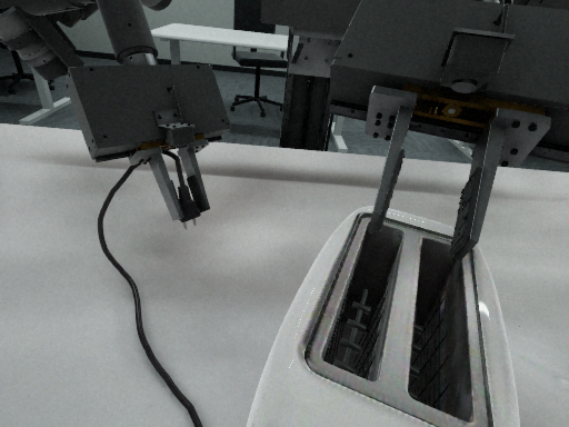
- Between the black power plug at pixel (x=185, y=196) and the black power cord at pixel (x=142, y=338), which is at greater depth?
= black power plug
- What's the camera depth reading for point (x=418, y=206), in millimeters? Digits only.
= 633
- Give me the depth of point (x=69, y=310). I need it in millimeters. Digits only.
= 363
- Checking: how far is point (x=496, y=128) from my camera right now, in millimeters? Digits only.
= 186
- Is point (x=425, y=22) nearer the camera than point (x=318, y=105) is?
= yes
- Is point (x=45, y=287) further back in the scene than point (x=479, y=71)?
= yes
